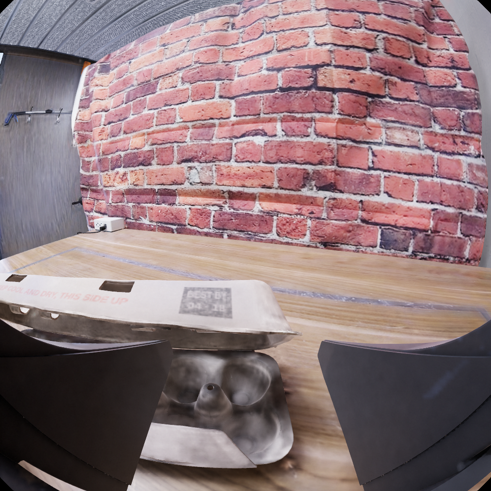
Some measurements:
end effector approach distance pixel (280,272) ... 31.8 cm
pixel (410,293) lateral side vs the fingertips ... Right
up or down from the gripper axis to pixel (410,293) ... Down
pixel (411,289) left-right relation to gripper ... Right
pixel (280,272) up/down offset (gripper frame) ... Down 14.1 cm
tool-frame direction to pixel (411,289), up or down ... Down
